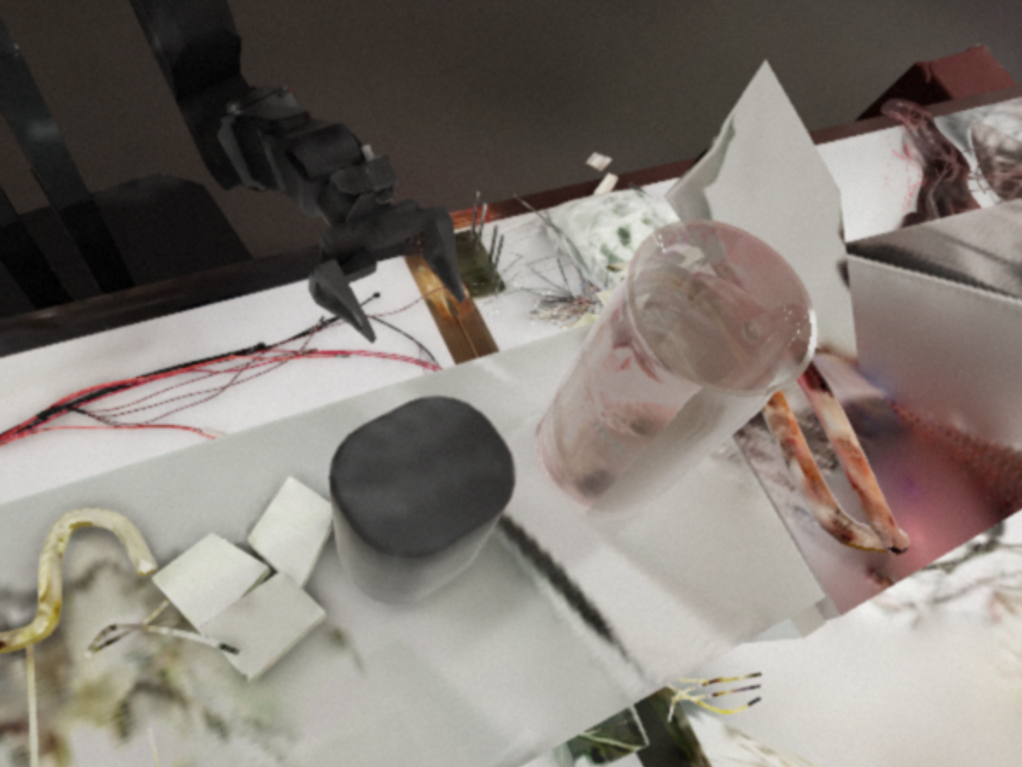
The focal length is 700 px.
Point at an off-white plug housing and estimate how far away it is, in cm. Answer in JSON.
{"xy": [273, 619], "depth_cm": 35.4}
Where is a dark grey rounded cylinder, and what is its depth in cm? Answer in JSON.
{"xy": [427, 462], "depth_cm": 30.2}
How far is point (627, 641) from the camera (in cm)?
41.0
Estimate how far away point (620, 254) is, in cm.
91.7
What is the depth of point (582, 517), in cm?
43.0
